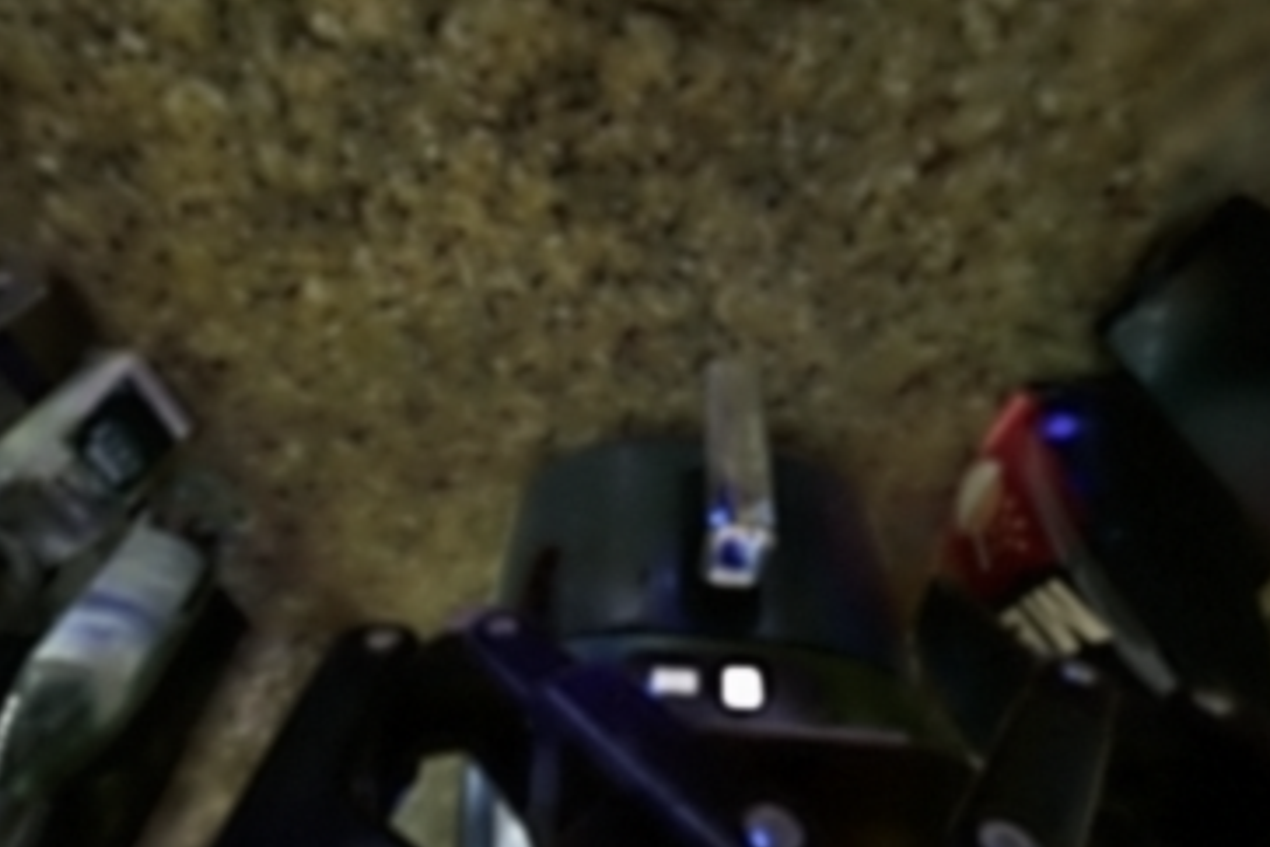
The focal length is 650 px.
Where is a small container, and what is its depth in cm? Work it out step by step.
Pixel: (103, 421)
Edges: (7, 531), (156, 382)
Span in pixels = √((156 - 7)² + (531 - 382)²) = 211 px
Real span ≈ 13.2 cm
Depth = focal length × real span / span in pixels = 650 × 13.2 / 211 = 40.7 cm
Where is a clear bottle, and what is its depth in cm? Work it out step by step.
Pixel: (75, 694)
Edges: (70, 607), (157, 675)
Span in pixels = √((157 - 70)² + (675 - 607)²) = 110 px
Real span ≈ 6.9 cm
Depth = focal length × real span / span in pixels = 650 × 6.9 / 110 = 40.8 cm
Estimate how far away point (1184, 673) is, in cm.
32.3
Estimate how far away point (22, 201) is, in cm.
37.2
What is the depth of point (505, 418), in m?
0.465
